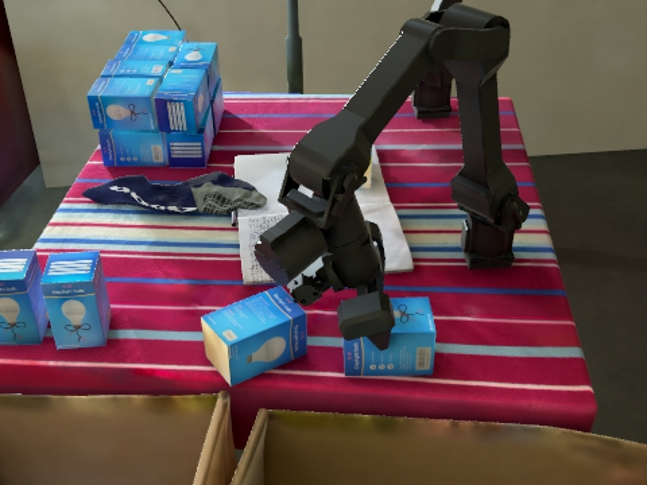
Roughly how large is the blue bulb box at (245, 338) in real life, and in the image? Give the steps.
True span ≈ 14.3 cm
Edges: (206, 355), (305, 313)
Span in the image = √((305 − 206)² + (355 − 313)²) = 108 px
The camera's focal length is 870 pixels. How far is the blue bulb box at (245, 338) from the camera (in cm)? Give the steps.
Depth = focal length × true span / span in the image = 870 × 14.3 / 108 = 115.2 cm
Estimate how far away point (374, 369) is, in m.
1.095
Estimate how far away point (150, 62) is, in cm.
158.0
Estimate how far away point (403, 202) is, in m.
1.417
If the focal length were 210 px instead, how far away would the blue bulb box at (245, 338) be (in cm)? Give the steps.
Depth = focal length × true span / span in the image = 210 × 14.3 / 108 = 27.8 cm
